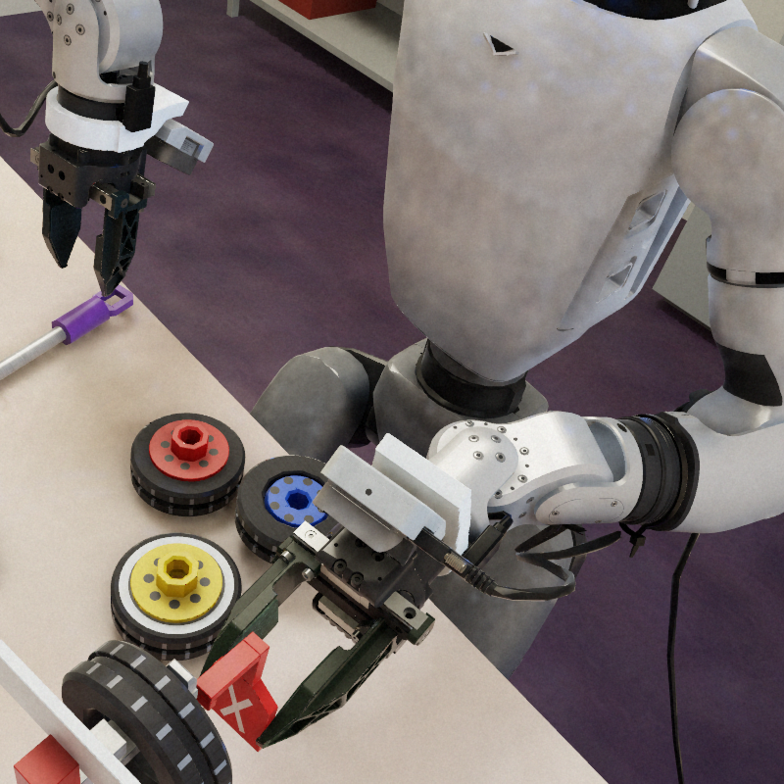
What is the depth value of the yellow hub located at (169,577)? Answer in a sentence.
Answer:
I'd estimate 47.4 cm.
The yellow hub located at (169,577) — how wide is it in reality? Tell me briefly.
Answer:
Around 5.0 cm, I'd say.
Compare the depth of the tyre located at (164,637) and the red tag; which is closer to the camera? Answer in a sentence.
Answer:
That would be the red tag.
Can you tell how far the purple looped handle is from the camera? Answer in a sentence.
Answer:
The camera is 63.9 cm from the purple looped handle.
